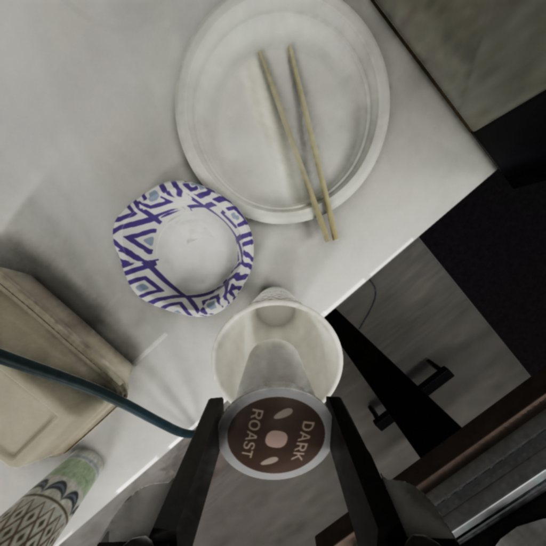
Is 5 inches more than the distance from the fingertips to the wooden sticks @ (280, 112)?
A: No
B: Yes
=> A: No
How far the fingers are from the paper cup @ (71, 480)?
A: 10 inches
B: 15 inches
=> B: 15 inches
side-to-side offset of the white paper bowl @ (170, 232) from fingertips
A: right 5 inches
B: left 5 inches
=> B: left 5 inches
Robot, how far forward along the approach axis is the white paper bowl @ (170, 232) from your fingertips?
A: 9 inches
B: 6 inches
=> B: 6 inches
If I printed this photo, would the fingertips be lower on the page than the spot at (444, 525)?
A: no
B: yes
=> A: no
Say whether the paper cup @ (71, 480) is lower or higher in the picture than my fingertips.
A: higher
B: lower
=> B: lower
